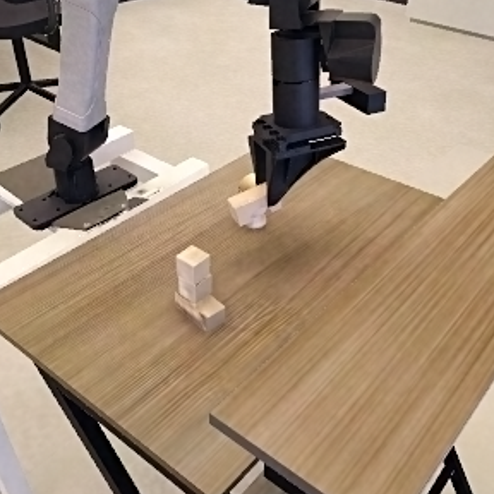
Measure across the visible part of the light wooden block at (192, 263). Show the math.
True size ~ 4.7 cm
Endpoints: (192, 245), (192, 284)
Size in the image = 284 - 245 = 39 px
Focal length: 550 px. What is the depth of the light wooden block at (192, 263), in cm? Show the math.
Depth = focal length * true size / size in the image = 550 * 4.7 / 39 = 66.3 cm
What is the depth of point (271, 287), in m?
0.729
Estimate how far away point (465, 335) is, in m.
0.493
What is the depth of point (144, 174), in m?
1.076
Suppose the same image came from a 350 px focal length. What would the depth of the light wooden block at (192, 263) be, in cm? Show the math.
Depth = focal length * true size / size in the image = 350 * 4.7 / 39 = 42.2 cm
